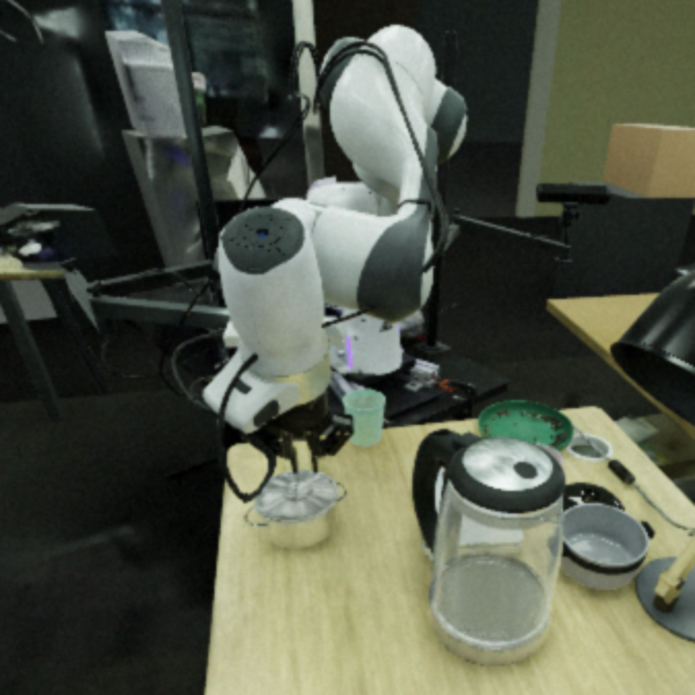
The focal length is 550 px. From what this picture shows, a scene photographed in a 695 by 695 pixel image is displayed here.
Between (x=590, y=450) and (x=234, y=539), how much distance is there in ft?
5.837

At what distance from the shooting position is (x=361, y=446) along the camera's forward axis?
1.019 metres

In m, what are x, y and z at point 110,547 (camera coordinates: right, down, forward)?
(-0.786, 0.697, 1.948)

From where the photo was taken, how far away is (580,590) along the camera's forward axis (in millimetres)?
666

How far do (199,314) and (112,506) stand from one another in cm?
159.3

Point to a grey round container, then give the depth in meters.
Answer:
(619, 549), 0.722 meters

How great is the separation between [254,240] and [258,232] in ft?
0.052

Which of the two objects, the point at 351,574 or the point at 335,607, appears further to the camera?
the point at 351,574

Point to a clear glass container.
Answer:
(506, 621)

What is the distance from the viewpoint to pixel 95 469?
2.377 metres

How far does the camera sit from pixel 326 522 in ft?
2.579

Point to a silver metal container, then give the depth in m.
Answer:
(285, 531), 0.769 m

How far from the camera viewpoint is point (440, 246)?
560 millimetres

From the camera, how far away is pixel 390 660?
23.65 inches

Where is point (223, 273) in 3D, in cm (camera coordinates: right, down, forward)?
(-9.8, -5.5, 51.2)

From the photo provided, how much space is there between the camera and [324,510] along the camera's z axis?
0.773m

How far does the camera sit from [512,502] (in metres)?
0.500

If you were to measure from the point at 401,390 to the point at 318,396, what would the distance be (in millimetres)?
723

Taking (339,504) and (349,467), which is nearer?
(339,504)
